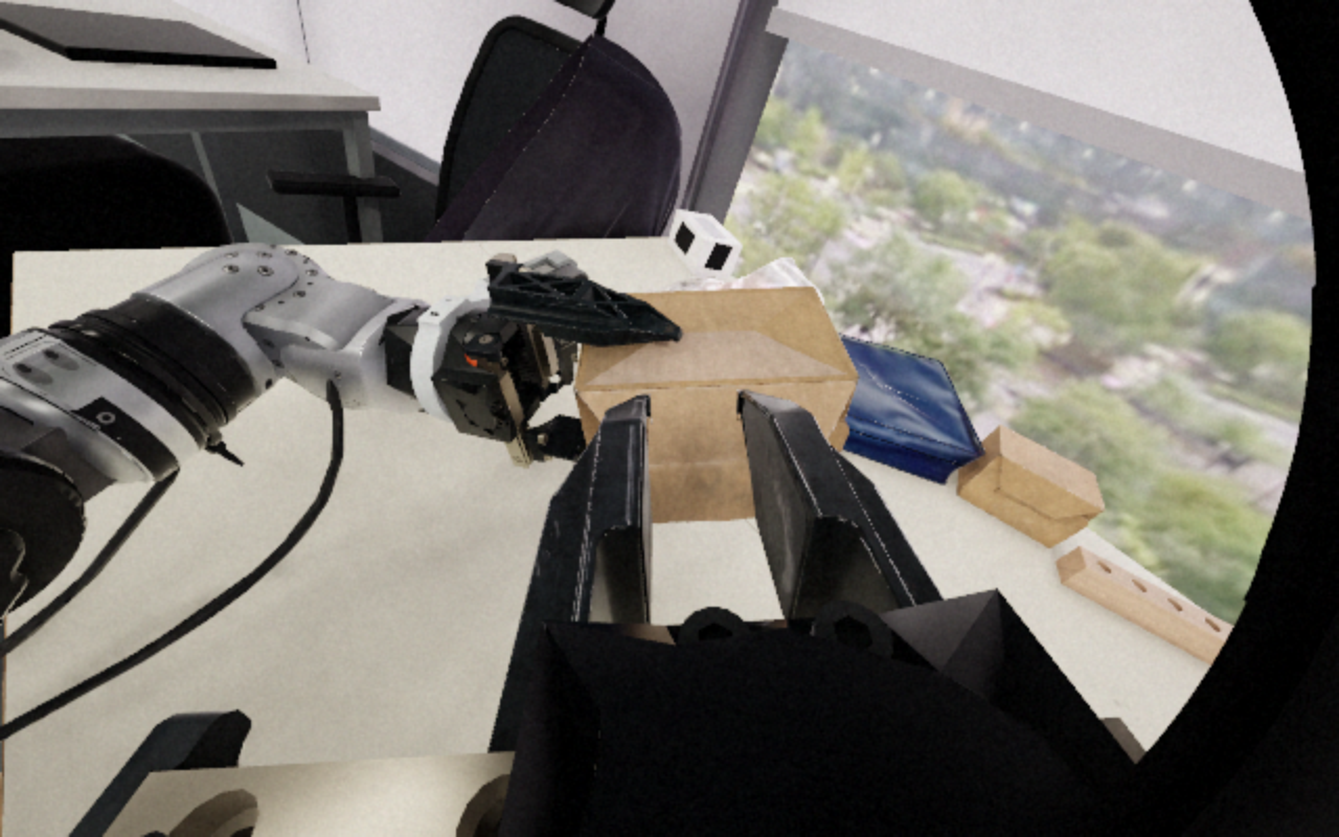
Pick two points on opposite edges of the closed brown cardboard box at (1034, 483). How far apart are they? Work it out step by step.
True size ≈ 9.2 cm
Edge pixels: (1010, 526), (1052, 452)
Apparent size = √((1052 - 1010)² + (526 - 452)²) = 85 px
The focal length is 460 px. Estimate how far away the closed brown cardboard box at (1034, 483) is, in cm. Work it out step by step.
Distance from the camera = focal length · true size / apparent size = 460 · 9.2 / 85 = 49.8 cm
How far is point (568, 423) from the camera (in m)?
0.257
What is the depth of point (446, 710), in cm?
24.3
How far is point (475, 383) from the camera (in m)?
0.192
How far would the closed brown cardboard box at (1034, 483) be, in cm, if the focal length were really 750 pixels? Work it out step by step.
Distance from the camera = focal length · true size / apparent size = 750 · 9.2 / 85 = 81.2 cm
